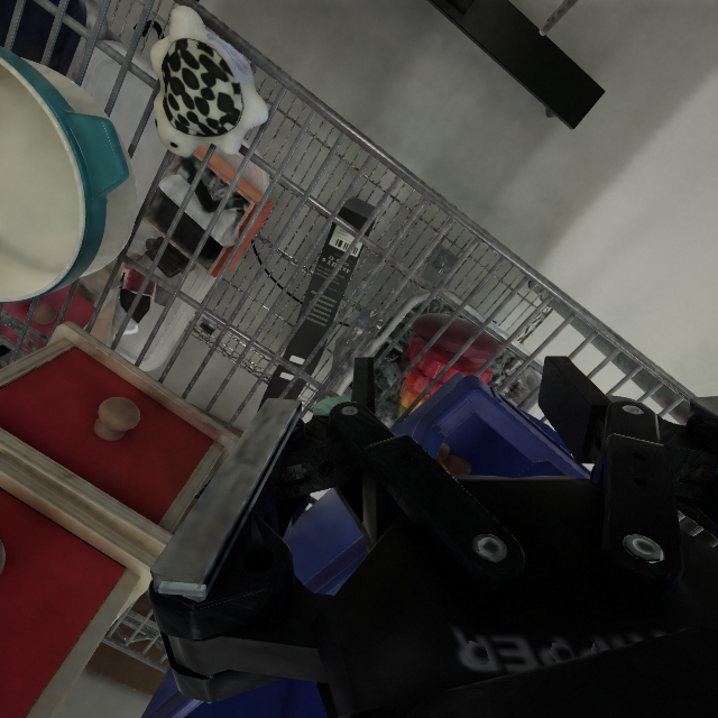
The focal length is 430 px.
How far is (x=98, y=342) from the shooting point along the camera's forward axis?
12.09 inches

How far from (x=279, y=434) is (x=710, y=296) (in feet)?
3.825

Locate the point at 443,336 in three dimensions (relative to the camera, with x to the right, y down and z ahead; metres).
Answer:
(0.129, -0.035, 0.657)

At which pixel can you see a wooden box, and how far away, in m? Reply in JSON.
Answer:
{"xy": [162, 459], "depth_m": 0.283}

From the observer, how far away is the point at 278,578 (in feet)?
0.241

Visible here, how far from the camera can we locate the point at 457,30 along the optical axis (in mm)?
799

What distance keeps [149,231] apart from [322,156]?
39.6cm

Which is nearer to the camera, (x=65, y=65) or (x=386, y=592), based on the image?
(x=386, y=592)

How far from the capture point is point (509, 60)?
748 millimetres

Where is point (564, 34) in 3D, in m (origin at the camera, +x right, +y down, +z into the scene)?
(0.374, -0.591, 0.787)

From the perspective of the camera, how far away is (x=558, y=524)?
0.085 meters

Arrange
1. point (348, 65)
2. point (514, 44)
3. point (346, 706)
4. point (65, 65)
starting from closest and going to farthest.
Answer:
point (346, 706) < point (65, 65) < point (514, 44) < point (348, 65)

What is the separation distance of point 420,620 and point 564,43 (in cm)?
102.1

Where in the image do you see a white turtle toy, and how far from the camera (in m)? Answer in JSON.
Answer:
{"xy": [208, 104], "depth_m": 0.225}

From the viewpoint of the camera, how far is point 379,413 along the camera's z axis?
2.831 ft

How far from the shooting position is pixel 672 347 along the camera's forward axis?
1001 mm

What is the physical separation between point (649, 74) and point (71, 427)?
1.056 meters

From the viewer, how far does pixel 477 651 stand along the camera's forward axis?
6.4cm
